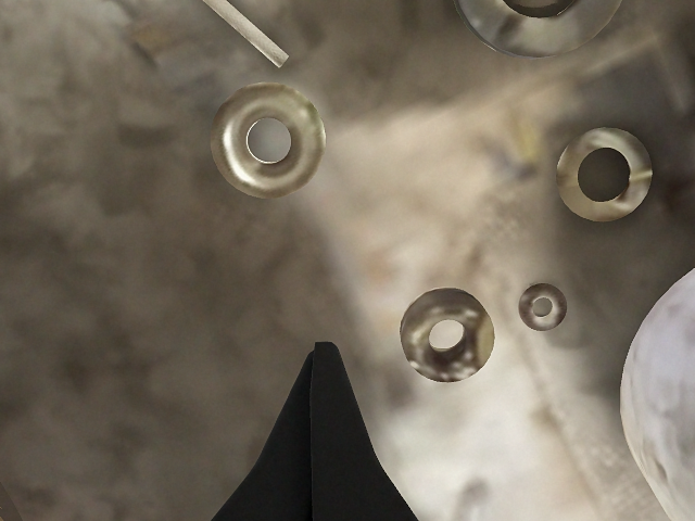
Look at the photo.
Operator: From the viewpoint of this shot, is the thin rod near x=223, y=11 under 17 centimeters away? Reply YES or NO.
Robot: NO
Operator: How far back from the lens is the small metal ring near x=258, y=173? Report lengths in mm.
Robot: 271 millimeters
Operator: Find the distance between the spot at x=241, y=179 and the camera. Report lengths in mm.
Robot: 271 millimeters
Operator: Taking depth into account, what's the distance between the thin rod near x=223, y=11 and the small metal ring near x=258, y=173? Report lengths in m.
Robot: 0.056 meters
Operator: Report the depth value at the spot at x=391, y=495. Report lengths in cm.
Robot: 8.5 centimeters
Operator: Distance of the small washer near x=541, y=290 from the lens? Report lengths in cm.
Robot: 28.8 centimeters
